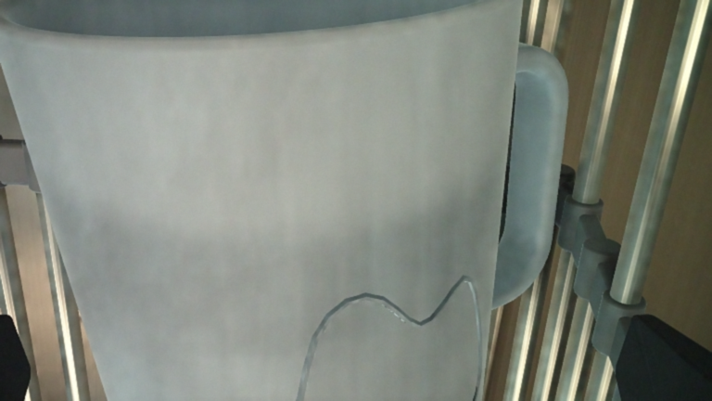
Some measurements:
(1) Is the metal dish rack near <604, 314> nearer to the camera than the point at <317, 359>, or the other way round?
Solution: The point at <317, 359>.
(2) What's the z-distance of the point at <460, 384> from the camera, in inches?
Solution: 4.5 inches.
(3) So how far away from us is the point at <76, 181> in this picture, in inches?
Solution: 3.5 inches.
